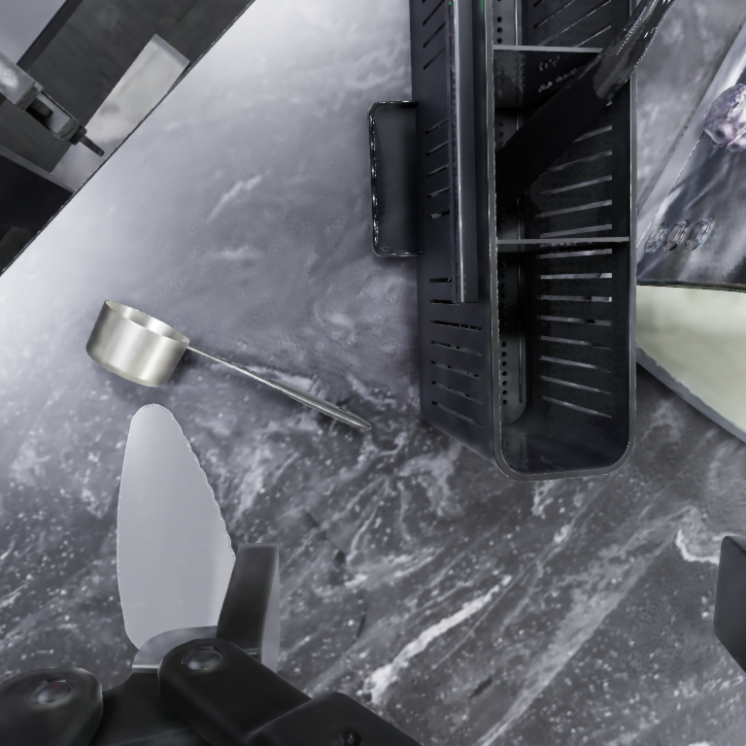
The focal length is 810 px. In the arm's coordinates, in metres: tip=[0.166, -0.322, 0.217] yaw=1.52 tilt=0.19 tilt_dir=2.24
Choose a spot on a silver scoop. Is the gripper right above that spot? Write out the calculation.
Silver scoop: at (120, 344)
Where the gripper would land: (328, 394)
Offset right in the picture ≈ -0.097 m
Offset up in the picture ≈ 0.030 m
Picture right, in the arm's axes = (cos(yaw), sin(yaw)) = (cos(1.52), sin(1.52)) = (0.051, 0.999)
Picture up, in the arm's axes = (-sin(yaw), cos(yaw)) = (-0.999, 0.051)
Move = offset right × picture right + offset up × picture up = -0.097 × (0.051, 0.999) + 0.030 × (-0.999, 0.051) = (-0.035, -0.095) m
Target = tip + move = (0.166, -0.322) + (-0.035, -0.095) = (0.131, -0.417) m
Distance to move = √((-0.035)² + (-0.095)²) = 0.101 m
Lined up (within 0.02 m)? 0.101 ≥ 0.02, so no
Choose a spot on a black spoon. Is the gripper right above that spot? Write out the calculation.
Black spoon: at (549, 135)
Where the gripper would land: (328, 394)
Offset right in the picture ≈ 0.083 m
Offset up in the picture ≈ 0.118 m
Picture right, in the arm's axes = (cos(yaw), sin(yaw)) = (cos(1.52), sin(1.52)) = (0.051, 0.999)
Picture up, in the arm's axes = (-sin(yaw), cos(yaw)) = (-0.999, 0.051)
Move = offset right × picture right + offset up × picture up = 0.083 × (0.051, 0.999) + 0.118 × (-0.999, 0.051) = (-0.114, 0.089) m
Target = tip + move = (0.166, -0.322) + (-0.114, 0.089) = (0.052, -0.233) m
Distance to move = √((-0.114)² + 0.089²) = 0.145 m
Lined up (within 0.02 m)? 0.145 ≥ 0.02, so no
